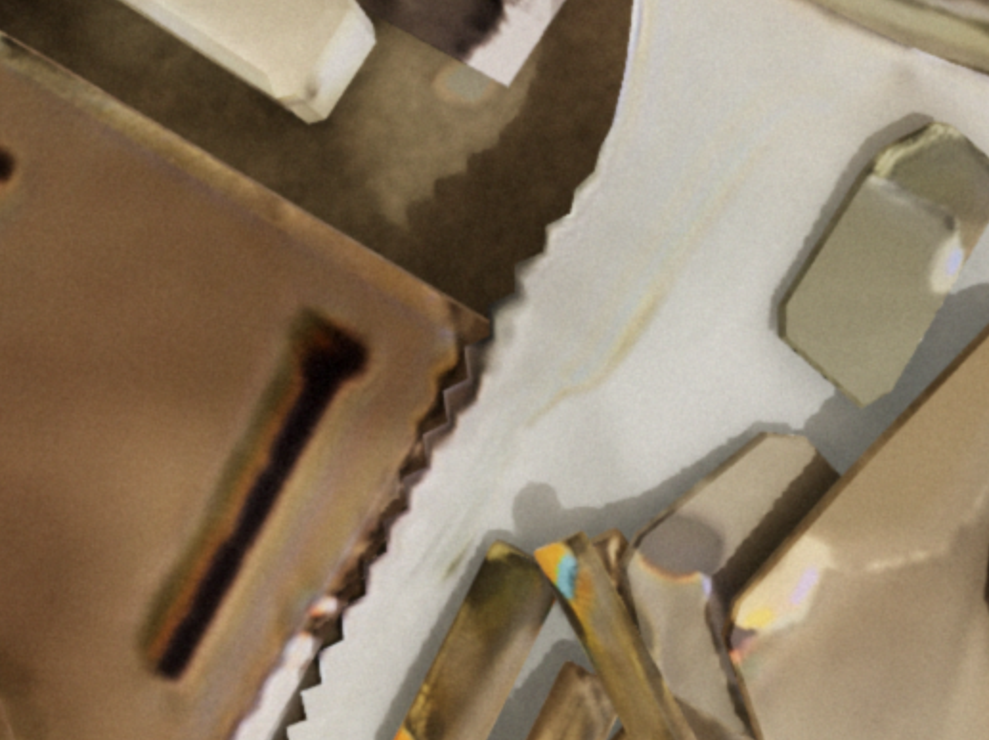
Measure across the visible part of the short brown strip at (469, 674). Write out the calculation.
Real size ≈ 2.1 cm
Edge pixels: (434, 657), (508, 694)
Size in the image = √((508 - 434)² + (694 - 657)²) = 83 px
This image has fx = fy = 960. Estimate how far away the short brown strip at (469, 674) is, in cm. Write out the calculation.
Distance = focal length × real size / size in the image = 960 × 2.1 / 83 = 24.3 cm
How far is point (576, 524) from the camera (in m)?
0.25
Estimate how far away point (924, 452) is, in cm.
22.4
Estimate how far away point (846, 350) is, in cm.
22.9
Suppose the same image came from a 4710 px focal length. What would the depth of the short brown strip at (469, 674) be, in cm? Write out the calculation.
Distance = focal length × real size / size in the image = 4710 × 2.1 / 83 = 119.2 cm
